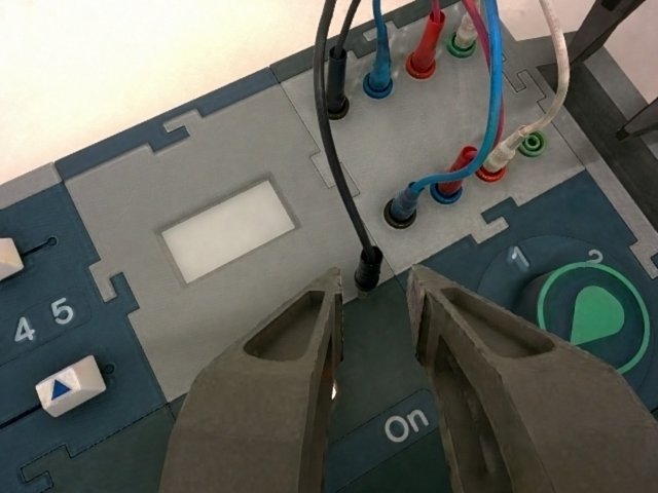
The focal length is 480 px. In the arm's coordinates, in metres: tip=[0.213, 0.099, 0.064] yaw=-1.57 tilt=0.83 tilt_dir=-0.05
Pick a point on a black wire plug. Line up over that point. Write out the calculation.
Black wire plug: at (368, 281)
Where the gripper would land: (356, 307)
Offset right in the image: about 0.001 m
Offset up in the image: about 0.005 m
Image right, in the arm's axes = (cos(yaw), sin(yaw)) = (cos(-1.57), sin(-1.57)) = (0.001, -1.000)
Image up, in the arm's axes = (-sin(yaw), cos(yaw)) = (1.000, 0.001)
Move = offset right * image right + offset up * image up = 0.001 * (0.001, -1.000) + 0.005 * (1.000, 0.001) = (0.005, -0.001) m
Goal = tip + move = (0.213, 0.099) + (0.005, -0.001) = (0.218, 0.098) m
Length of the move = sqrt(0.005^2 + (-0.001)^2) = 0.005 m
Lined up before moving (within 0.02 m)? 0.005 < 0.02, so yes
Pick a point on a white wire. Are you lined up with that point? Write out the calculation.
White wire: at (561, 65)
Where the gripper would land: (356, 307)
Offset right in the image: about 0.051 m
Offset up in the image: about 0.060 m
Image right, in the arm's axes = (cos(yaw), sin(yaw)) = (cos(-1.57), sin(-1.57)) = (0.001, -1.000)
Image up, in the arm's axes = (-sin(yaw), cos(yaw)) = (1.000, 0.001)
Move = offset right * image right + offset up * image up = 0.051 * (0.001, -1.000) + 0.060 * (1.000, 0.001) = (0.060, -0.051) m
Goal = tip + move = (0.213, 0.099) + (0.060, -0.051) = (0.273, 0.048) m
Length of the move = sqrt(0.060^2 + (-0.051)^2) = 0.079 m
Lined up (within 0.02 m)? 0.079 >= 0.02, so no
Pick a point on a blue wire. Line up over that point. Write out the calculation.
Blue wire: at (470, 169)
Where the gripper would land: (356, 307)
Offset right in the image: about 0.028 m
Offset up in the image: about 0.034 m
Image right, in the arm's axes = (cos(yaw), sin(yaw)) = (cos(-1.57), sin(-1.57)) = (0.001, -1.000)
Image up, in the arm's axes = (-sin(yaw), cos(yaw)) = (1.000, 0.001)
Move = offset right * image right + offset up * image up = 0.028 * (0.001, -1.000) + 0.034 * (1.000, 0.001) = (0.034, -0.028) m
Goal = tip + move = (0.213, 0.099) + (0.034, -0.028) = (0.247, 0.071) m
Length of the move = sqrt(0.034^2 + (-0.028)^2) = 0.044 m
Lined up before moving (within 0.02 m)? 0.044 >= 0.02, so no
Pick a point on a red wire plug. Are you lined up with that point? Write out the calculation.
Red wire plug: at (419, 57)
Where the gripper would land: (356, 307)
Offset right in the image: about 0.027 m
Offset up in the image: about 0.108 m
Image right, in the arm's axes = (cos(yaw), sin(yaw)) = (cos(-1.57), sin(-1.57)) = (0.001, -1.000)
Image up, in the arm's axes = (-sin(yaw), cos(yaw)) = (1.000, 0.001)
Move = offset right * image right + offset up * image up = 0.027 * (0.001, -1.000) + 0.108 * (1.000, 0.001) = (0.108, -0.027) m
Goal = tip + move = (0.213, 0.099) + (0.108, -0.027) = (0.321, 0.072) m
Length of the move = sqrt(0.108^2 + (-0.027)^2) = 0.111 m
Lined up (within 0.02 m)? 0.111 >= 0.02, so no
